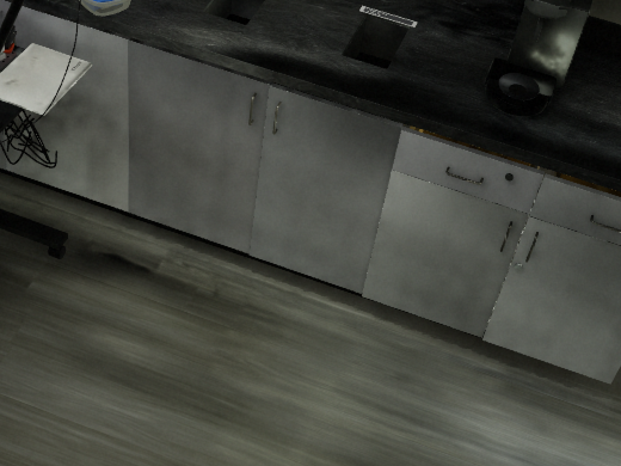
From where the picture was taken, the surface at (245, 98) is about 3.18 meters away.
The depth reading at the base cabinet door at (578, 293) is 3.19 meters.
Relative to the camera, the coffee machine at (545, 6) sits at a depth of 2.96 meters.
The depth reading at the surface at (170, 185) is 3.52 meters.
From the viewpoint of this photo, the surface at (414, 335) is 3.58 meters away.
